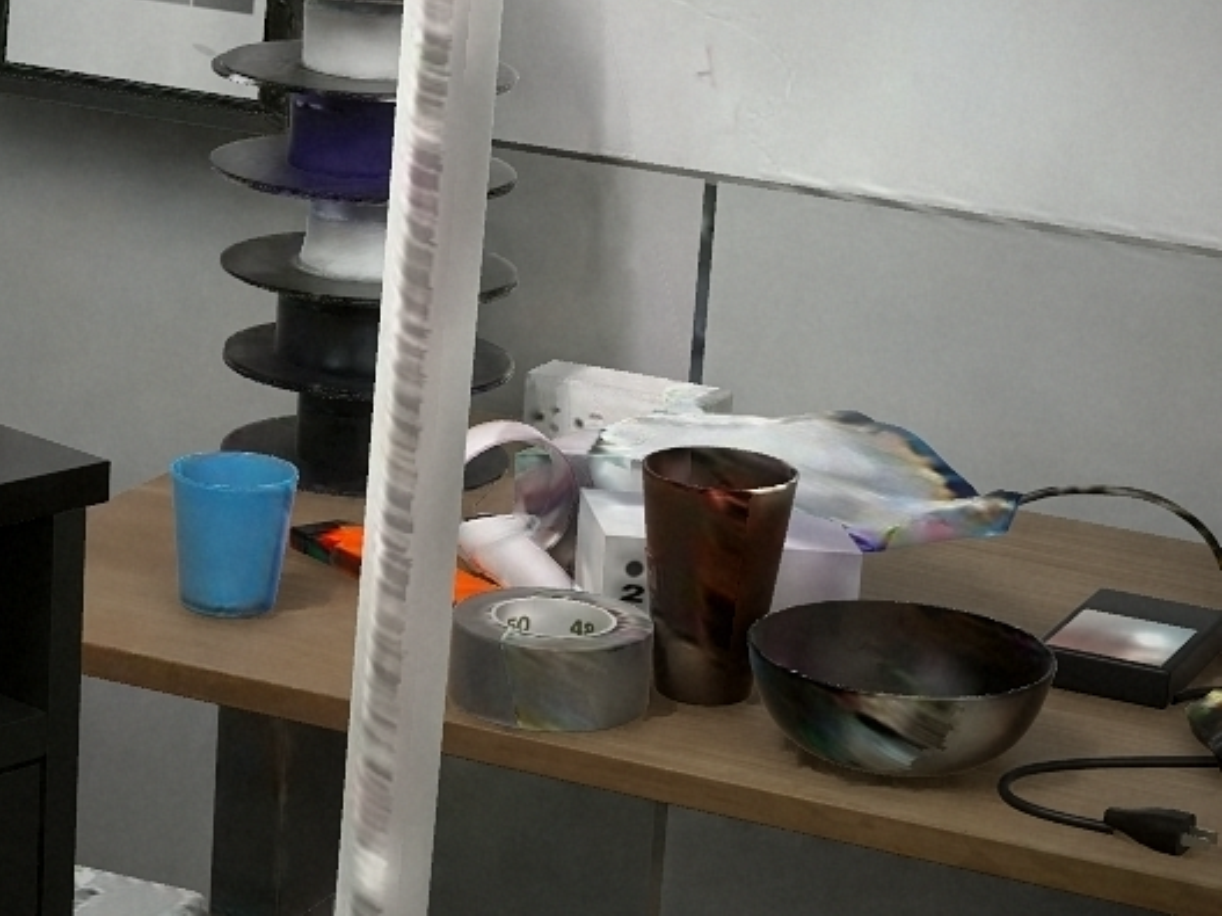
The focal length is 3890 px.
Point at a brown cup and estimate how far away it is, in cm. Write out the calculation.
Pixel: (724, 513)
Endpoints: (670, 700), (725, 447)
Apparent span = sqrt((725 - 670)^2 + (700 - 447)^2) = 259 px
Actual span: about 15.1 cm
Depth = focal length * actual span / apparent span = 3890 * 15.1 / 259 = 226.8 cm
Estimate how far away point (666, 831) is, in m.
2.86
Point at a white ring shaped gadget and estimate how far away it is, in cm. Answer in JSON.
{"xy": [525, 539], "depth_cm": 235.9}
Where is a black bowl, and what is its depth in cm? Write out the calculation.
Pixel: (831, 657)
Endpoints: (758, 688), (1049, 688)
Apparent span = 1049 - 758 = 291 px
Actual span: about 15.8 cm
Depth = focal length * actual span / apparent span = 3890 * 15.8 / 291 = 211.2 cm
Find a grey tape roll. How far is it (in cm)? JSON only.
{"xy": [515, 638], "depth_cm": 216.2}
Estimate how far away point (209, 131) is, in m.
2.92
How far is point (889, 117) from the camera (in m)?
2.68
